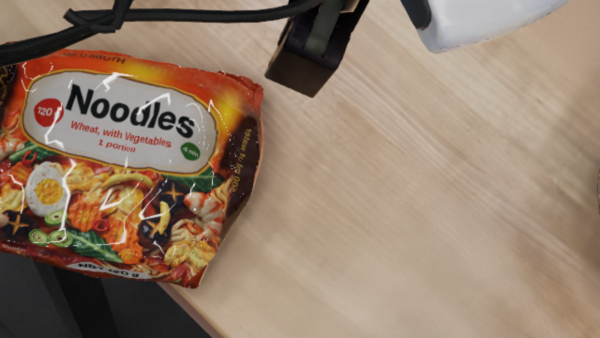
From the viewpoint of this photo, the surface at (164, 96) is 78.2 centimeters away.
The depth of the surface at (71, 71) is 78.8 centimeters.
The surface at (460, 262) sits 80.2 centimeters from the camera.
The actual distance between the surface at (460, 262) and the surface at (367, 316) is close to 6.6 centimeters.
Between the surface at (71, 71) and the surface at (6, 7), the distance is 8.8 centimeters.
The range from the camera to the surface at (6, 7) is 84.5 centimeters.
